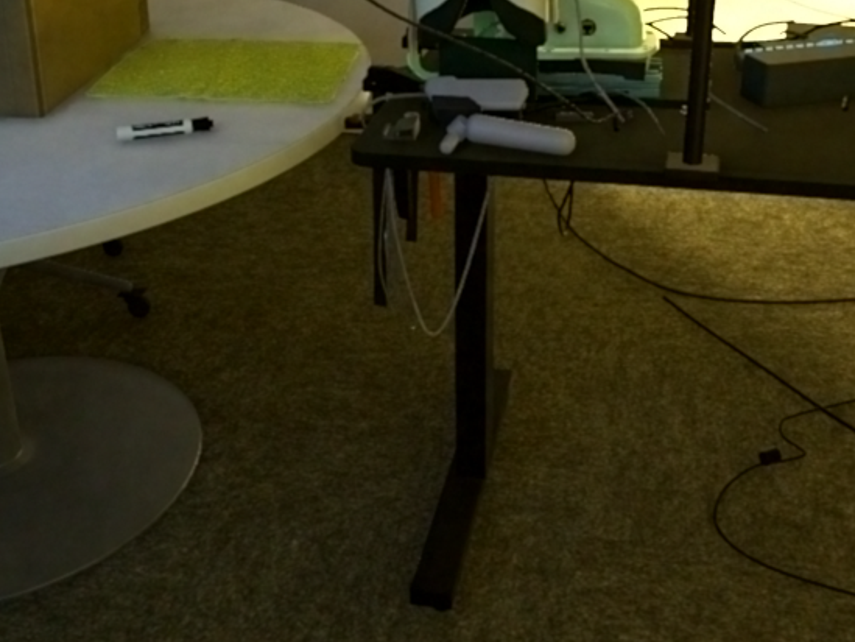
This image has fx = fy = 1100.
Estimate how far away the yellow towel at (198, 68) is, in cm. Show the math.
Actual size ≈ 36.9 cm
Edge pixels: (113, 66), (348, 73)
Size in pixels = √((348 - 113)² + (73 - 66)²) = 235 px
Depth = focal length × actual size / size in pixels = 1100 × 36.9 / 235 = 172.7 cm
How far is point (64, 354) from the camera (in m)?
2.300
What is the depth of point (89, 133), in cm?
143.4
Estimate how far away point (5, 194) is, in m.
1.247
